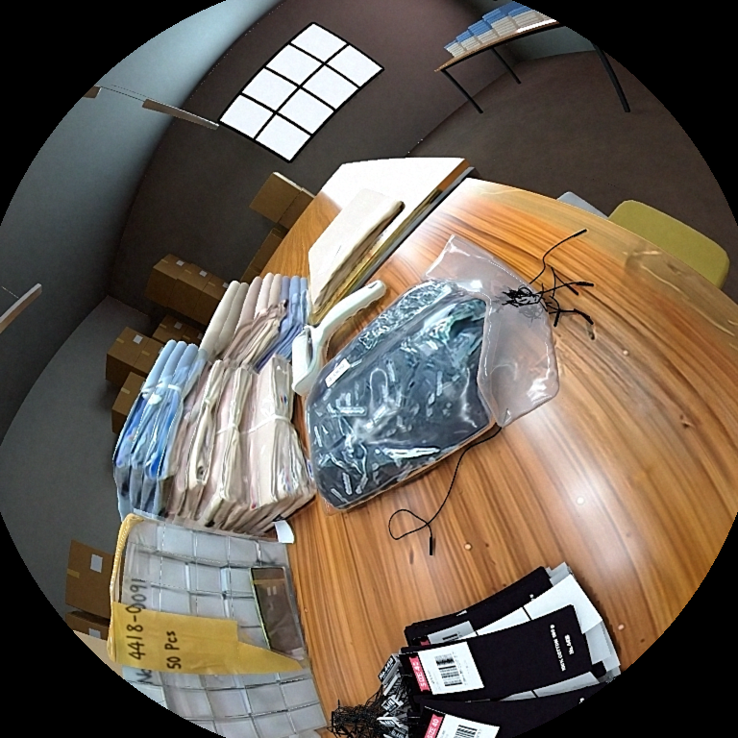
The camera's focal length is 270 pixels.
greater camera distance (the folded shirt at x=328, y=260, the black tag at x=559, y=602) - The folded shirt
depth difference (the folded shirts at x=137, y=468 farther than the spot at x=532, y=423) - 6.6 cm
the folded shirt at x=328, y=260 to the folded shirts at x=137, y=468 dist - 47.1 cm
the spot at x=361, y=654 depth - 15.4 cm
